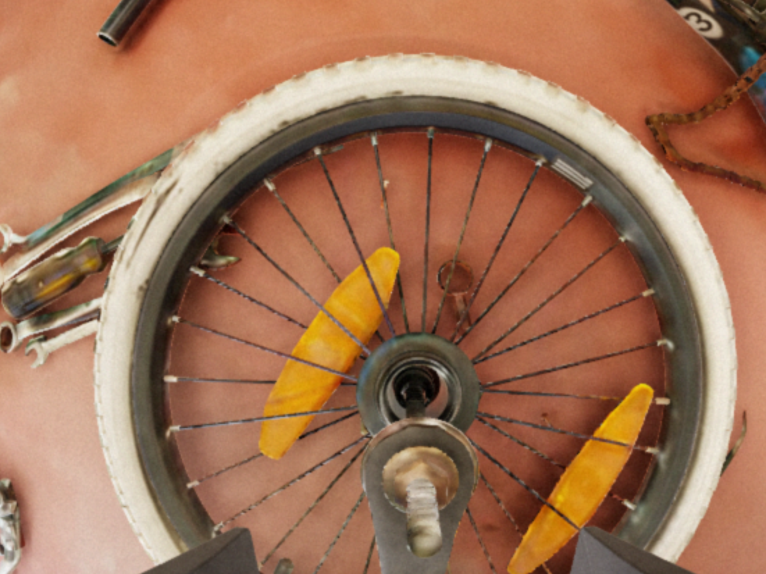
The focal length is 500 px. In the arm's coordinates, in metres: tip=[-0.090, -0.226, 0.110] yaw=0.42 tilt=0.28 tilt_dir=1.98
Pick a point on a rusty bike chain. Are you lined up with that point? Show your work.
Rusty bike chain: at (762, 63)
Spot straight below the gripper: (412, 470)
Error right in the picture ≈ 0.225 m
Error up in the picture ≈ 0.222 m
Picture right, in the arm's axes = (cos(yaw), sin(yaw)) = (cos(0.42), sin(0.42)) = (0.913, 0.408)
Picture up, in the arm's axes = (-sin(yaw), cos(yaw)) = (-0.408, 0.913)
Move = error right * picture right + error up * picture up = 0.225 * (0.913, 0.408) + 0.222 * (-0.408, 0.913) = (0.115, 0.294) m
Target = tip + move = (-0.090, -0.226) + (0.115, 0.294) = (0.025, 0.068) m
Distance to move = sqrt(0.115^2 + 0.294^2) = 0.316 m
Lined up (within 0.02 m)? 0.316 >= 0.02, so no
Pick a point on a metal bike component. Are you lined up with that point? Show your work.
Metal bike component: at (412, 519)
Spot straight below the gripper: (412, 470)
Error right in the picture ≈ -0.001 m
Error up in the picture ≈ -0.009 m
Picture right, in the arm's axes = (cos(yaw), sin(yaw)) = (cos(0.42), sin(0.42)) = (0.913, 0.408)
Picture up, in the arm's axes = (-sin(yaw), cos(yaw)) = (-0.408, 0.913)
Move = error right * picture right + error up * picture up = -0.001 * (0.913, 0.408) + (-0.009) * (-0.408, 0.913) = (0.003, -0.009) m
Target = tip + move = (-0.090, -0.226) + (0.003, -0.009) = (-0.087, -0.235) m
Distance to move = sqrt(0.003^2 + (-0.009)^2) = 0.009 m
Lined up (within 0.02 m)? 0.009 < 0.02, so yes
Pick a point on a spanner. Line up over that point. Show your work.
Spanner: at (38, 324)
Spot straight below the gripper: (412, 470)
Error right in the picture ≈ -0.265 m
Error up in the picture ≈ 0.055 m
Picture right, in the arm's axes = (cos(yaw), sin(yaw)) = (cos(0.42), sin(0.42)) = (0.913, 0.408)
Picture up, in the arm's axes = (-sin(yaw), cos(yaw)) = (-0.408, 0.913)
Move = error right * picture right + error up * picture up = -0.265 * (0.913, 0.408) + 0.055 * (-0.408, 0.913) = (-0.264, -0.058) m
Target = tip + move = (-0.090, -0.226) + (-0.264, -0.058) = (-0.354, -0.284) m
Distance to move = sqrt((-0.264)^2 + (-0.058)^2) = 0.270 m
Lined up before the move (within 0.02 m)? 0.270 >= 0.02, so no
